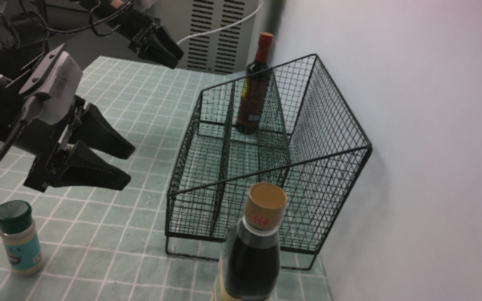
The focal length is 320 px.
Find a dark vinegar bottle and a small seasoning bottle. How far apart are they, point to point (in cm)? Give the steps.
Dark vinegar bottle: pixel (246, 263), depth: about 26.6 cm
Small seasoning bottle: pixel (18, 247), depth: about 38.7 cm
Gap across the image: about 27.3 cm
Depth gap = 38.7 - 26.6 = 12.1 cm
Straight-line distance = sqrt(gap across the image^2 + depth gap^2) = sqrt(27.3^2 + 12.1^2) = 29.9 cm
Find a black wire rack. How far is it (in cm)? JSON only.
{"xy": [169, 209], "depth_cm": 43.1}
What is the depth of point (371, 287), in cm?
37.7
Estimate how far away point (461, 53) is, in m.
0.29
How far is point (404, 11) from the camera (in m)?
0.39
